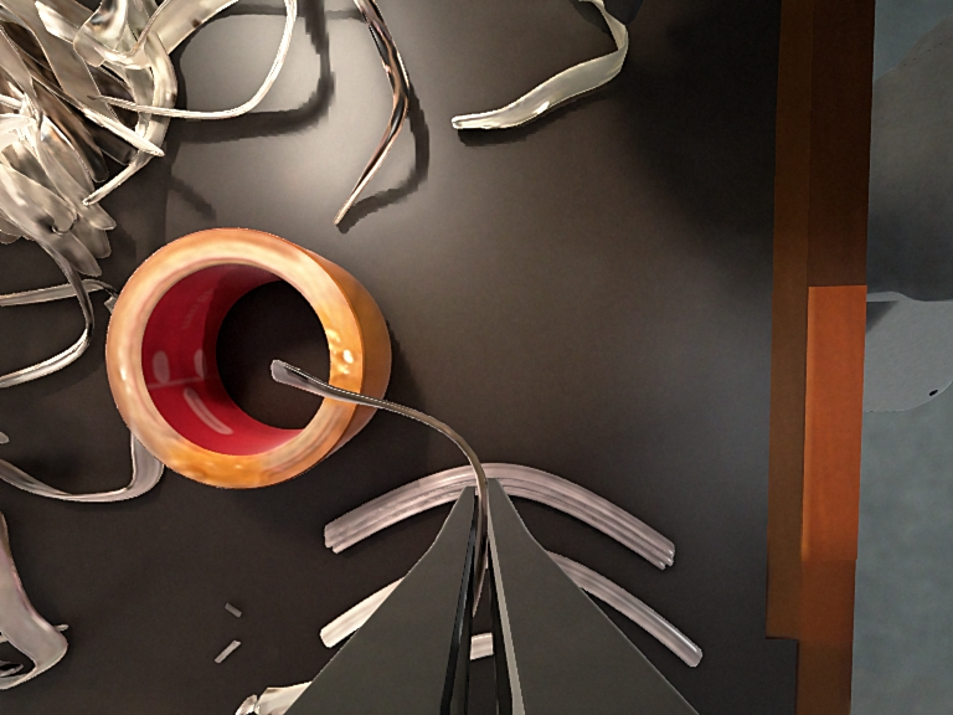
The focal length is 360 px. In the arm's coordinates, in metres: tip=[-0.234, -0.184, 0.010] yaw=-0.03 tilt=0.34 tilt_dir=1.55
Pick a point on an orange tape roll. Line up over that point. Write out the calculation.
Orange tape roll: at (180, 289)
Where the gripper would land: (481, 435)
Gap right in the picture ≈ -0.119 m
Gap up in the picture ≈ 0.070 m
Picture right, in the arm's axes = (cos(yaw), sin(yaw)) = (cos(-0.03), sin(-0.03)) = (1.000, -0.030)
Picture up, in the arm's axes = (-sin(yaw), cos(yaw)) = (0.030, 1.000)
Move = gap right * picture right + gap up * picture up = -0.119 * (1.000, -0.030) + 0.070 * (0.030, 1.000) = (-0.117, 0.074) m
Goal = tip + move = (-0.234, -0.184) + (-0.117, 0.074) = (-0.351, -0.110) m
Length of the move = sqrt((-0.117)^2 + 0.074^2) = 0.138 m
Already lined up (within 0.02 m)? 0.138 >= 0.02, so no
